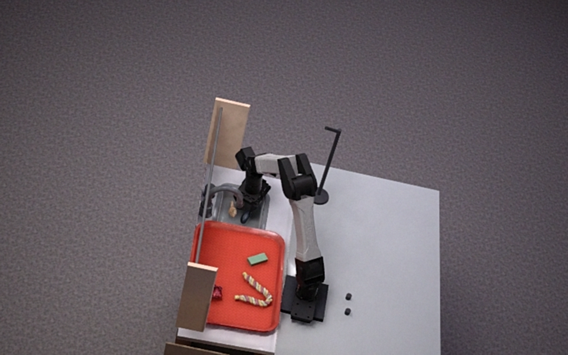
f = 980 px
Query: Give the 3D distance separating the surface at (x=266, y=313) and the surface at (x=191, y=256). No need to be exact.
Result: The distance of the surface at (x=266, y=313) from the surface at (x=191, y=256) is about 0.3 m.
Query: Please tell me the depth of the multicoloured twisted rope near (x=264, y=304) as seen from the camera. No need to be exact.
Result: The depth of the multicoloured twisted rope near (x=264, y=304) is 3.0 m.
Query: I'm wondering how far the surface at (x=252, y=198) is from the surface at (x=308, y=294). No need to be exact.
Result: The actual distance between the surface at (x=308, y=294) and the surface at (x=252, y=198) is close to 0.4 m.
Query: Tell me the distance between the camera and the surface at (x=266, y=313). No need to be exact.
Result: In this image, the depth of the surface at (x=266, y=313) is roughly 3.0 m.
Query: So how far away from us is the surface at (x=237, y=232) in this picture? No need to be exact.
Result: The surface at (x=237, y=232) lies at roughly 3.2 m from the camera.
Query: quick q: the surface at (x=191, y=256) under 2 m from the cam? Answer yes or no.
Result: No.
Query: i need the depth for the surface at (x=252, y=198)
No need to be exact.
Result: Along the camera's viewing axis, the surface at (x=252, y=198) is 3.3 m out.
